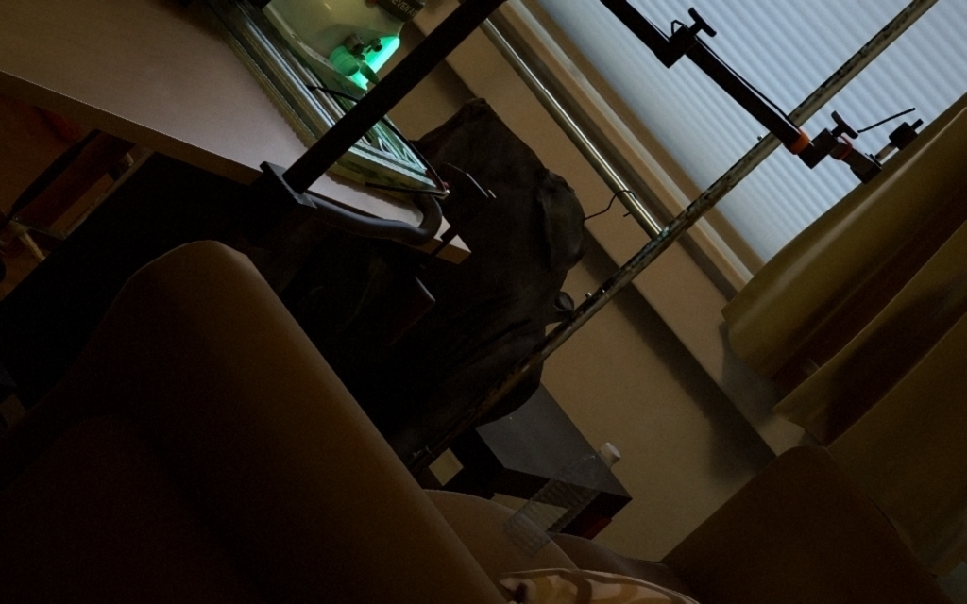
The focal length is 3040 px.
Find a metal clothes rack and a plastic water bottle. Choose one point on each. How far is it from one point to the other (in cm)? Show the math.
Metal clothes rack: pixel (611, 285), depth ≈ 449.6 cm
Plastic water bottle: pixel (569, 485), depth ≈ 411.7 cm
Difference across the image ≈ 28.2 cm
Depth difference = 449.6 − 411.7 = 37.9 cm
Straight-line distance = √(difference across the image² + depth difference²) = √(28.2² + 37.9²) = 47.2 cm
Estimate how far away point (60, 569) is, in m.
3.086
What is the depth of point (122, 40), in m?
3.498
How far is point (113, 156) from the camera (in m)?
4.930
